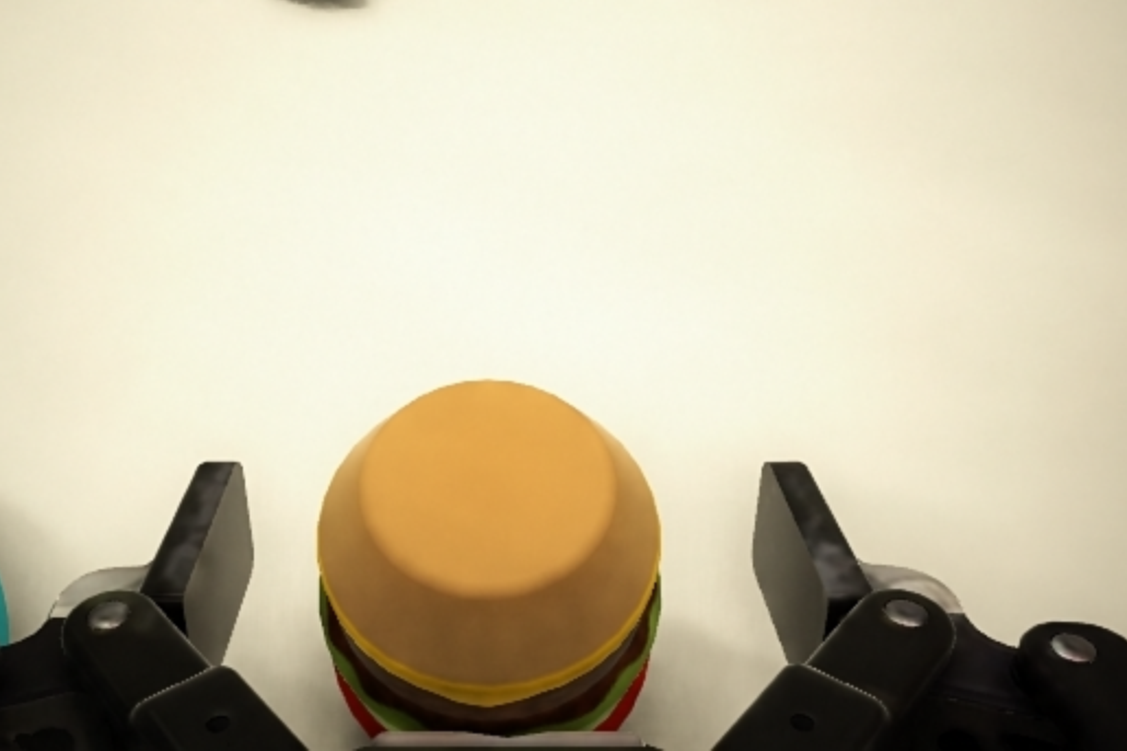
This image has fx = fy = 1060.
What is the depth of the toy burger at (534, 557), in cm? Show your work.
Actual size ≈ 4.8 cm
Edges: (317, 561), (660, 555)
Apparent size = √((660 - 317)² + (561 - 555)²) = 343 px
Distance = focal length × actual size / apparent size = 1060 × 4.8 / 343 = 14.8 cm
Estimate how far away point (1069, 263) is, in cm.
25.3
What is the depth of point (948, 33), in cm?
31.3
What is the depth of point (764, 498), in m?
0.17
